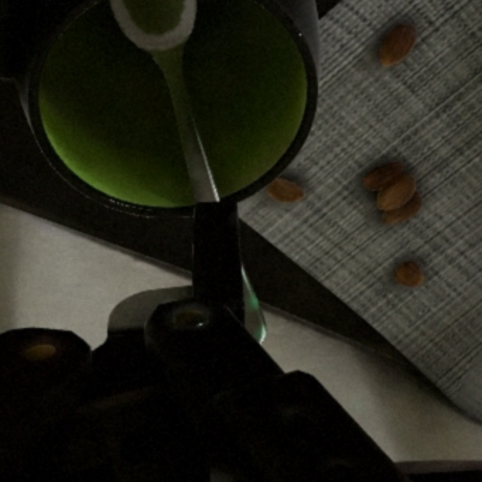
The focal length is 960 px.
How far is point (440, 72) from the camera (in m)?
0.43
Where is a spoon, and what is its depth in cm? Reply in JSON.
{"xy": [164, 19], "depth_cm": 34.8}
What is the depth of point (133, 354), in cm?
12.4
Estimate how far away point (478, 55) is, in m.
0.42
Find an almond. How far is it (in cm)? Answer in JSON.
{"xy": [416, 198], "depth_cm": 46.1}
